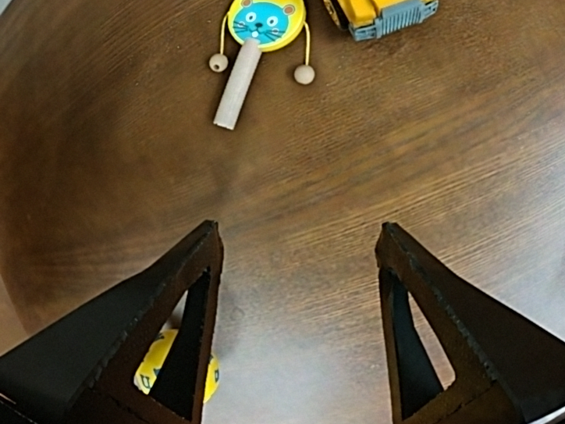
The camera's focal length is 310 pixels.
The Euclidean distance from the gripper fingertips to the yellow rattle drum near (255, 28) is fourteen centimetres.
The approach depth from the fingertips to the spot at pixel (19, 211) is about eleven centimetres.
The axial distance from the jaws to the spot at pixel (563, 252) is three centimetres.
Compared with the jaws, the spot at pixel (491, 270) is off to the right.
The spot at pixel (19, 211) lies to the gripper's left.
